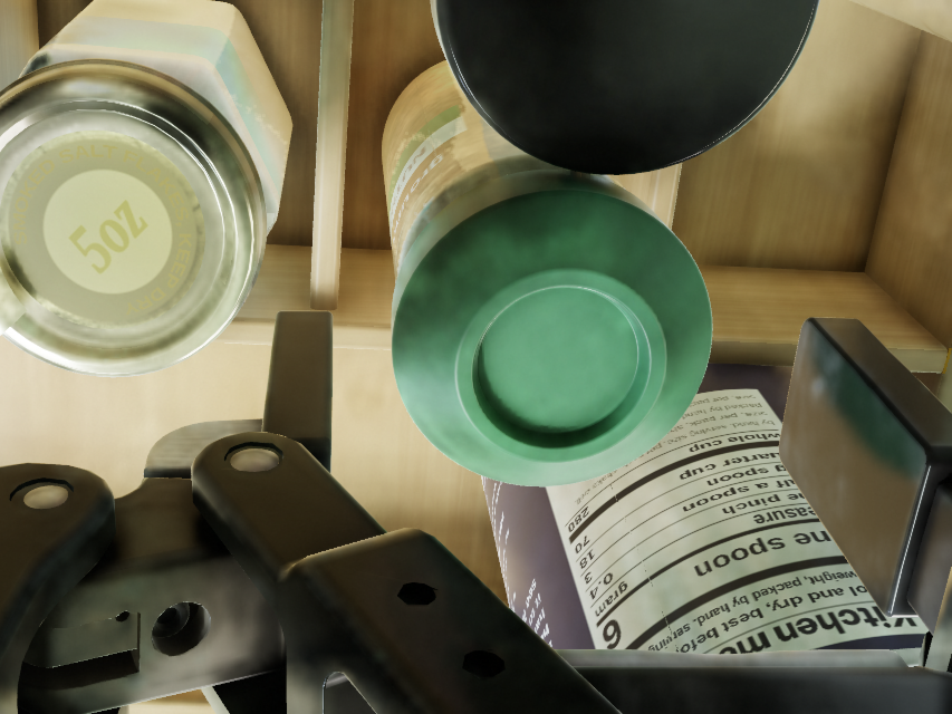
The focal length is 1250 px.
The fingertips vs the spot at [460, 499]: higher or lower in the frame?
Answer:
higher
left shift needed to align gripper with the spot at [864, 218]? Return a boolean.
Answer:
false
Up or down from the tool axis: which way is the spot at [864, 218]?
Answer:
down
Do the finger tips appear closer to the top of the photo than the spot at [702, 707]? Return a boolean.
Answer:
true
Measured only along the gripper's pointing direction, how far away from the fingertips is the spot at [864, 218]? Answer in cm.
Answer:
10.8 centimetres
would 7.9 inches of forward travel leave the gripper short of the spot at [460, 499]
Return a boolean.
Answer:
false
